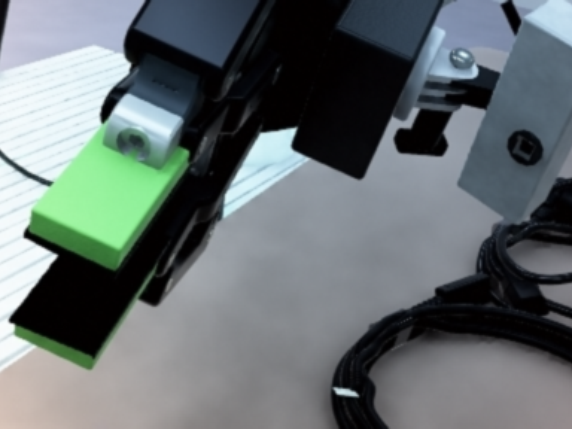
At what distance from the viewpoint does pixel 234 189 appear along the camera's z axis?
3.324 feet

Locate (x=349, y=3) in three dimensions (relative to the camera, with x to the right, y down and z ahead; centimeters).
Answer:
(2.1, -6.8, 31.4)

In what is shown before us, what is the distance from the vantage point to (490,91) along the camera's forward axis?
336 millimetres

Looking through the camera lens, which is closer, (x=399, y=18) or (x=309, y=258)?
(x=399, y=18)

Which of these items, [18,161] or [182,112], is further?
[18,161]

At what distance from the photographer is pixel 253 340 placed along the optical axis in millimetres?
528

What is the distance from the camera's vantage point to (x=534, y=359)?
54.1cm

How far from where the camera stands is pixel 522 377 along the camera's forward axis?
524 millimetres

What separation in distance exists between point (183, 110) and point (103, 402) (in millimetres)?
259

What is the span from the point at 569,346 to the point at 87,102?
79.3 cm

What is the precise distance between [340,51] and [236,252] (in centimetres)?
32.2

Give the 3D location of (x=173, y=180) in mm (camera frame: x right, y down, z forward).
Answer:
(-28, -8, 244)

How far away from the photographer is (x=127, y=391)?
1.561 feet

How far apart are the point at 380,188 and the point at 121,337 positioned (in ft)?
0.917

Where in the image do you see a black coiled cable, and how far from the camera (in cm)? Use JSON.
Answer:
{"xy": [554, 338], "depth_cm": 54.5}

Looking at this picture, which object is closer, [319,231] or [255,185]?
[319,231]

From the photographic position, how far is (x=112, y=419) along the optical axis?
0.456 metres

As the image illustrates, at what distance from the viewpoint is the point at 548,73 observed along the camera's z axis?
30.4 cm
